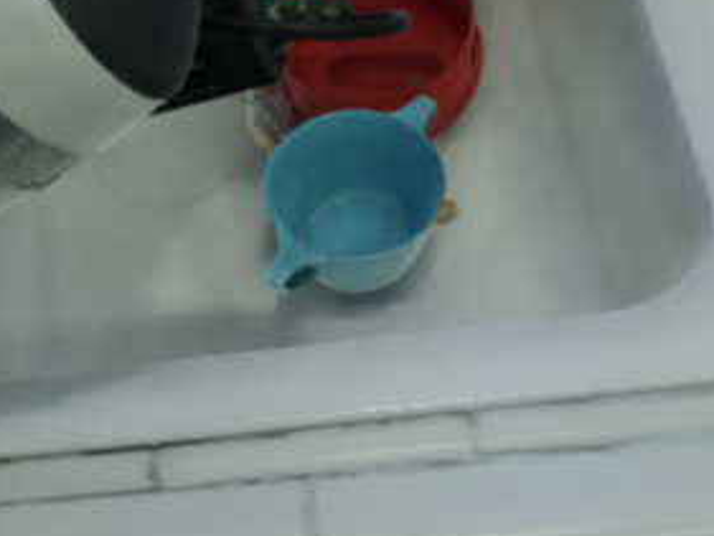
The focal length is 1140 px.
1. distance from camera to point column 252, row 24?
0.330 m
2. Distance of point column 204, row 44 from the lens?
0.392 m
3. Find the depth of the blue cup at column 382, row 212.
0.678 m
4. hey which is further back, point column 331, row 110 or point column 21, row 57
Point column 331, row 110
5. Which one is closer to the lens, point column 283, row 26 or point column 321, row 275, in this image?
Point column 283, row 26
